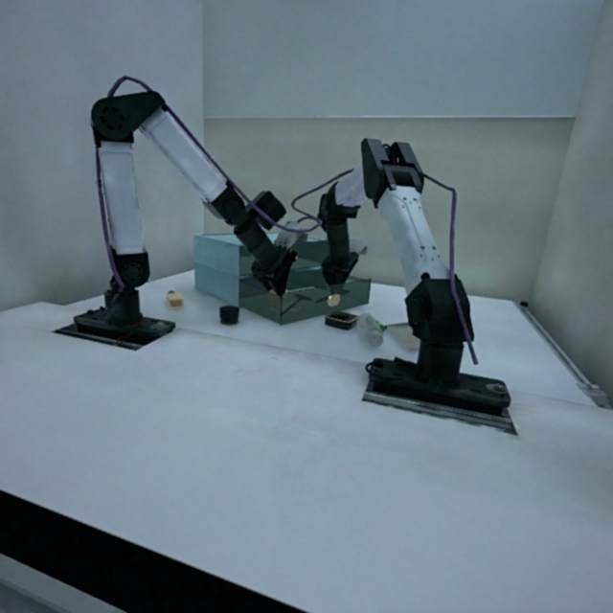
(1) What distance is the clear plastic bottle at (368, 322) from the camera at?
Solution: Close to 78.0 centimeters.
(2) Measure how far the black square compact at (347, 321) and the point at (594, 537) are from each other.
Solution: About 55.4 centimeters.
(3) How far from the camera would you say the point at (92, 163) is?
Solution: Close to 96.5 centimeters.
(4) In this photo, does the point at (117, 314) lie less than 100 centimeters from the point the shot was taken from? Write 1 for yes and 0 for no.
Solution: 1
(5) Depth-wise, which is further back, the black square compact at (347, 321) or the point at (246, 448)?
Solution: The black square compact at (347, 321).
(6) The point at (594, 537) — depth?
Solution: I'd estimate 33.2 centimeters.
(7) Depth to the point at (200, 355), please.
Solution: About 64.8 centimeters from the camera.
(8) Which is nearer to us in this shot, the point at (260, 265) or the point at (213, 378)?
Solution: The point at (213, 378) is nearer the lens.
